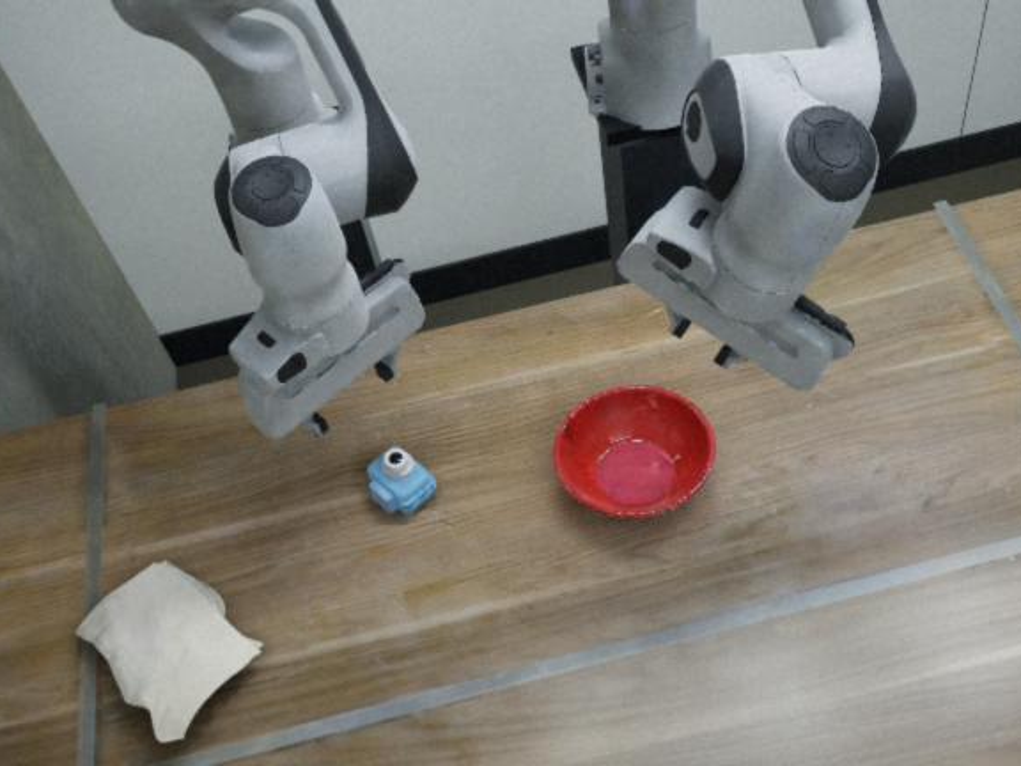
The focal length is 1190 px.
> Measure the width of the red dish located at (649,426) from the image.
0.17 meters or so.
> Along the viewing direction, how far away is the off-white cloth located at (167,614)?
Roughly 1.21 meters.
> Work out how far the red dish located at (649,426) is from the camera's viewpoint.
I'd estimate 1.28 meters.
